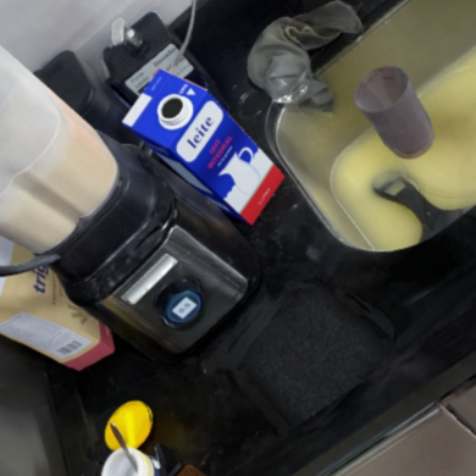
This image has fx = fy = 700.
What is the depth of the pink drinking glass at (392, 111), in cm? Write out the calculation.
Actual size ≈ 13.2 cm
Opposite edges: (372, 70), (416, 157)
Size in pixels = √((416 - 372)² + (157 - 70)²) = 97 px
Distance from the camera = focal length · actual size / size in pixels = 700 · 13.2 / 97 = 95.3 cm
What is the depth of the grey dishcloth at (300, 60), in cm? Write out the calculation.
Actual size ≈ 13.8 cm
Opposite edges: (283, 102), (324, 4)
Size in pixels = √((324 - 283)² + (102 - 4)²) = 106 px
Distance from the camera = focal length · actual size / size in pixels = 700 · 13.8 / 106 = 91.1 cm
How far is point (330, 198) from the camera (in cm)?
95.4
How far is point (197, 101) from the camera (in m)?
0.724
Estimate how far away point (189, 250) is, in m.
0.707
